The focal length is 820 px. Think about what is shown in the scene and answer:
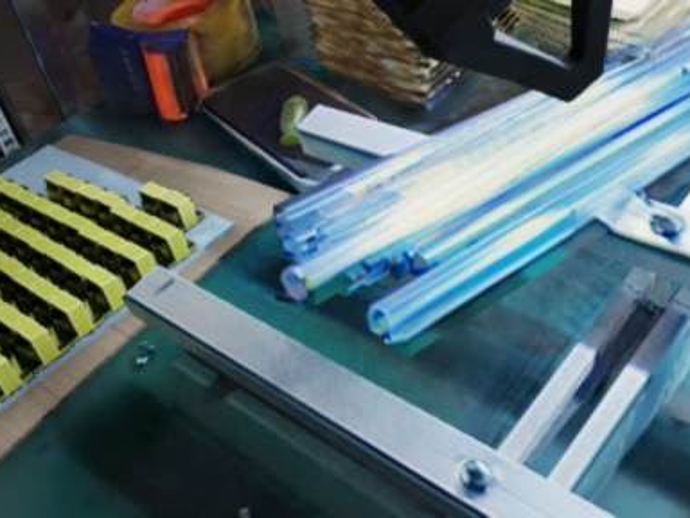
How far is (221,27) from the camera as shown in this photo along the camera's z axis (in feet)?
2.177

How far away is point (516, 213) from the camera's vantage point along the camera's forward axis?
32.7 centimetres

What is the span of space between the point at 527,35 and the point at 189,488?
44.4 cm

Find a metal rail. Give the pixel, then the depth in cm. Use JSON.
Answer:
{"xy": [403, 446], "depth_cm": 29.5}

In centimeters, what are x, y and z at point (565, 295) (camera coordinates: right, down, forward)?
(11.1, 1.9, 41.7)

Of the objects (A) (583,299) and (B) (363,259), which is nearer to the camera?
(B) (363,259)

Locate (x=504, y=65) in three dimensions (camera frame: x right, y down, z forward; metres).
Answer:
(0.043, -0.052, 0.221)

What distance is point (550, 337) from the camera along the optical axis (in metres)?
0.397

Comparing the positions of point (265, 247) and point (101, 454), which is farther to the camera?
point (265, 247)

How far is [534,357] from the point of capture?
0.390 meters

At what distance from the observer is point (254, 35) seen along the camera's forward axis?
27.54 inches

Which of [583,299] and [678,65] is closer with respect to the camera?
[583,299]

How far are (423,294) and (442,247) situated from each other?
0.040m

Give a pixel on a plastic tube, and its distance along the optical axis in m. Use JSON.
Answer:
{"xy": [530, 225], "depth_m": 0.304}

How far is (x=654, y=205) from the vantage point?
1.110 ft

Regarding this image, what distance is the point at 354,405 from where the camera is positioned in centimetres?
31.4

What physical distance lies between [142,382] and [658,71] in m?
0.317

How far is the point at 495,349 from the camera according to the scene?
15.66 inches

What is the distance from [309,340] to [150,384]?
8.6cm
